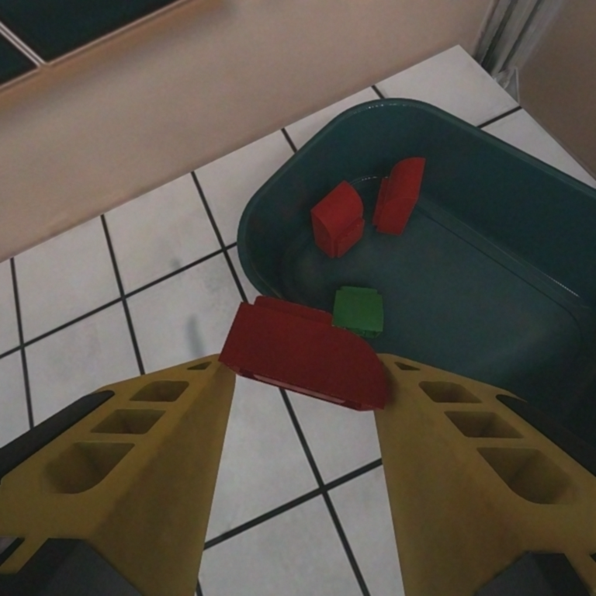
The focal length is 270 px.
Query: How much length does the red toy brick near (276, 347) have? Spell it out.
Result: Forty-six millimetres.
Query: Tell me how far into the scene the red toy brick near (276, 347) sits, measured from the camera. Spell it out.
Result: Seventy-nine millimetres.
